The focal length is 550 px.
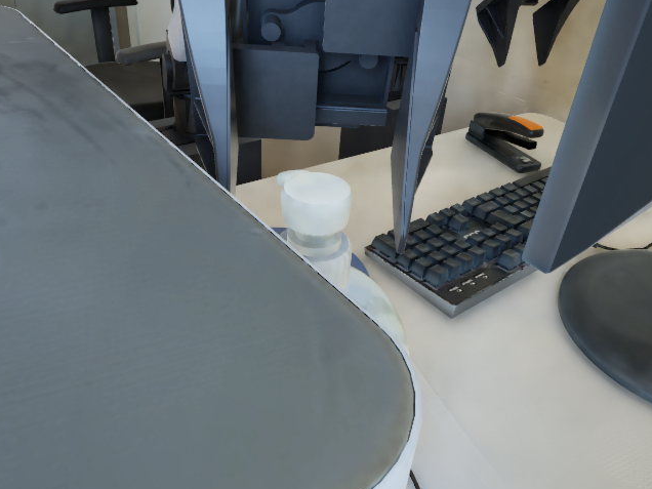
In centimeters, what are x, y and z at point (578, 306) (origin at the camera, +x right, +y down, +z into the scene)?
(24.2, 5.9, 52.6)

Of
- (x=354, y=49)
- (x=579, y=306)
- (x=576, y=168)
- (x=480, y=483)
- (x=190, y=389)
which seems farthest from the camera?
(x=579, y=306)

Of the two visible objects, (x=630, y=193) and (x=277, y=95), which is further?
(x=630, y=193)

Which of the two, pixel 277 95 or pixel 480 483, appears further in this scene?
pixel 480 483

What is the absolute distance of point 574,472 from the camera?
0.394m

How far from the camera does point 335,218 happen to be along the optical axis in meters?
0.207

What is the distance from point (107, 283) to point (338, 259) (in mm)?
110

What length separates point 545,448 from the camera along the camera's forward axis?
1.342 feet

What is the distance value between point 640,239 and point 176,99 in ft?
2.097

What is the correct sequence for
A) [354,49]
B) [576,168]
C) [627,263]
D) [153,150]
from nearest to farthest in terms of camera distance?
[153,150] < [354,49] < [576,168] < [627,263]

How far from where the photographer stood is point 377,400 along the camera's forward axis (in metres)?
0.100

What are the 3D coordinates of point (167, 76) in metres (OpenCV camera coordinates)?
(-0.214, -0.227, 0.750)

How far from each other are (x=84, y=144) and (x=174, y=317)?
0.094 metres

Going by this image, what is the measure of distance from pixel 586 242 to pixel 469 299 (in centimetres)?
20.1

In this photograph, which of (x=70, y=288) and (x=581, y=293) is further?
(x=581, y=293)

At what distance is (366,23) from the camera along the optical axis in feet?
0.812

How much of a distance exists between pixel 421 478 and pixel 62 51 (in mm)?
339

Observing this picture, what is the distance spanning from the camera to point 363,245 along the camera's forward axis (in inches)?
24.21

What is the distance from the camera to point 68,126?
0.191m

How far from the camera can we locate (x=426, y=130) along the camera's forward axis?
235mm

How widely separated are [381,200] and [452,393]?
31.1 centimetres

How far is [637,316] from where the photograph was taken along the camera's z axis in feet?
1.702

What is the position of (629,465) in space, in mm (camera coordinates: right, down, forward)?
(221, 161, 401)
